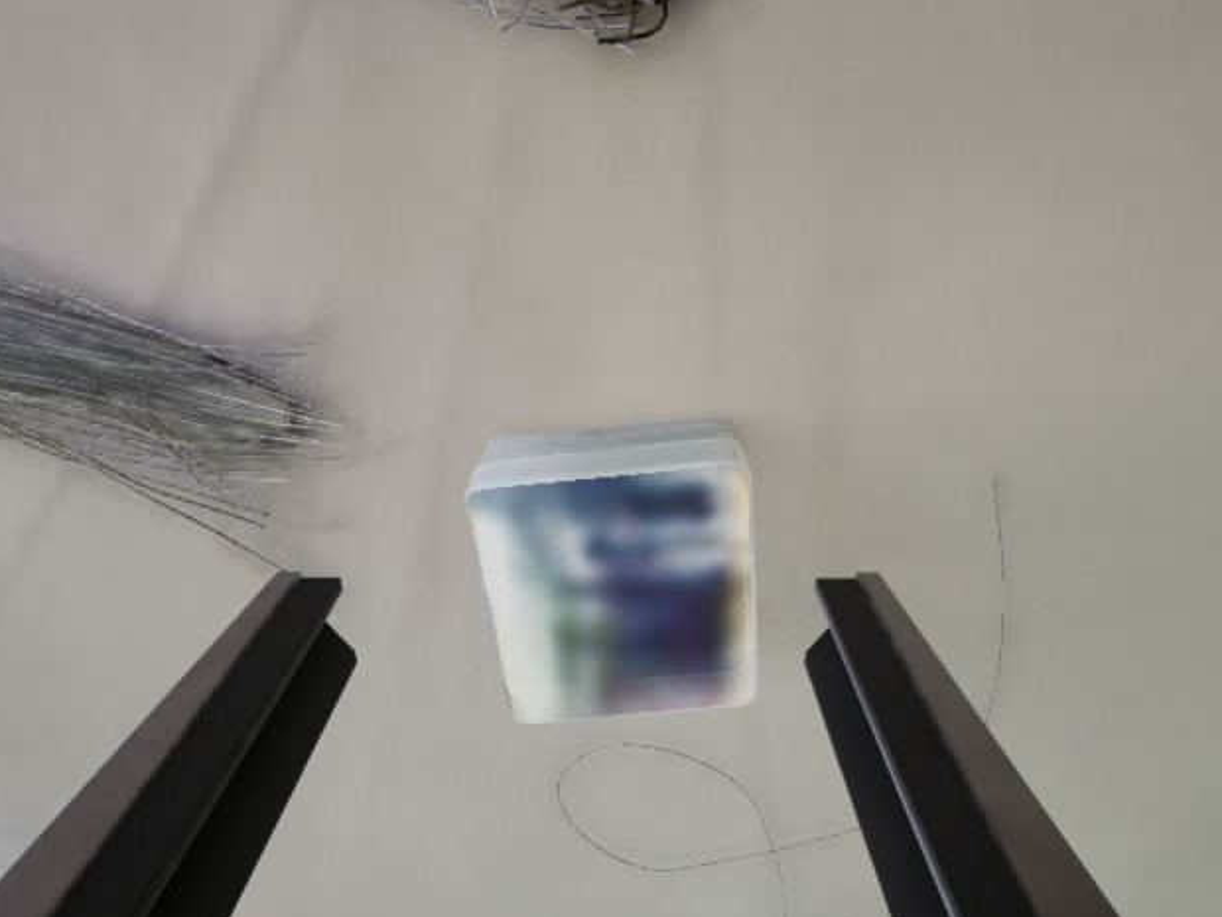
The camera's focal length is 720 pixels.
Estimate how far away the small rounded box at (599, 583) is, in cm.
18.0
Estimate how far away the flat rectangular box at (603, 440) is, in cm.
18.6
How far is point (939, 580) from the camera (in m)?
0.21
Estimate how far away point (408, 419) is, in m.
0.19
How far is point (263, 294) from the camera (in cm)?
17.9
